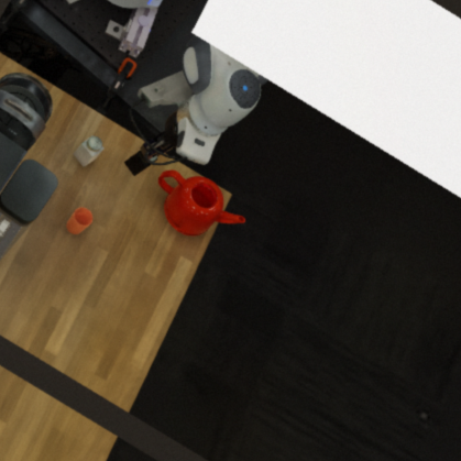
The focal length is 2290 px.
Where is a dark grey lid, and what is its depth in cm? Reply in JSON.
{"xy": [20, 205], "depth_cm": 415.9}
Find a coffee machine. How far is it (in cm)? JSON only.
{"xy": [14, 106], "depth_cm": 410.7}
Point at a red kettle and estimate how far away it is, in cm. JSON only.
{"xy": [180, 201], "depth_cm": 455.5}
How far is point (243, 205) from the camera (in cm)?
558.4
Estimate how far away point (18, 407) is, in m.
4.322
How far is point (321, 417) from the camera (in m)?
5.387
